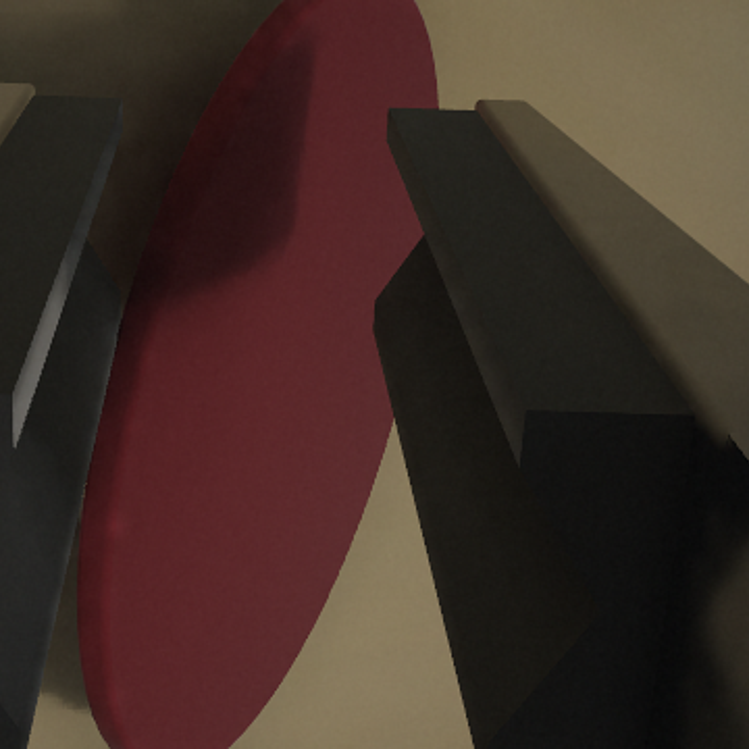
### Relative to the TCP, is the spot at (639, 92) off to the right?
yes

### How far is it, along the gripper's heading, from the fingertips to the spot at (311, 202)?
27 mm

### How far must you still advance to be level with the spot at (639, 92)?
137 mm

